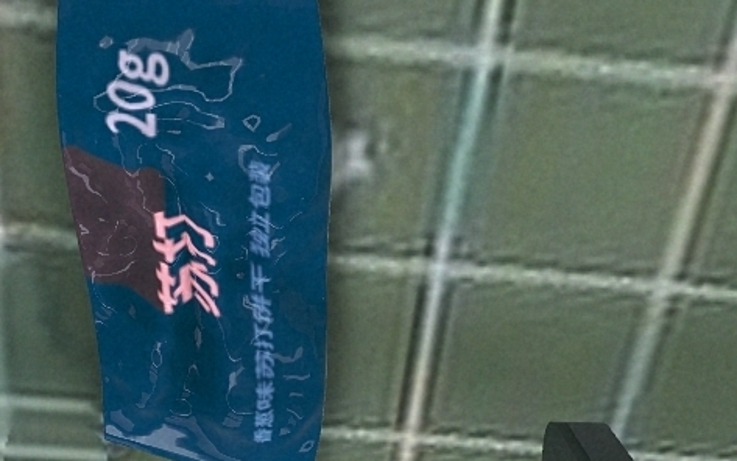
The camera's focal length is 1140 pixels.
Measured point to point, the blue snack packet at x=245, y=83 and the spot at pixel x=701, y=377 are 13 cm apart.
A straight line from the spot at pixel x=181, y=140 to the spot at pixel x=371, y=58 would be 4 cm long.
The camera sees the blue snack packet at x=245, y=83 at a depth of 22 cm.
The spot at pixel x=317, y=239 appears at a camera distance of 24 cm.
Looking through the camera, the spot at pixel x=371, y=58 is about 23 cm away.
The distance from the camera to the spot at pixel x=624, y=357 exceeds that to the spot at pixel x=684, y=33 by 4 cm.
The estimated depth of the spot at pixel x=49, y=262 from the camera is 25 cm.
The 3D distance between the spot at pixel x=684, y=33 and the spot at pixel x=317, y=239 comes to 8 cm.
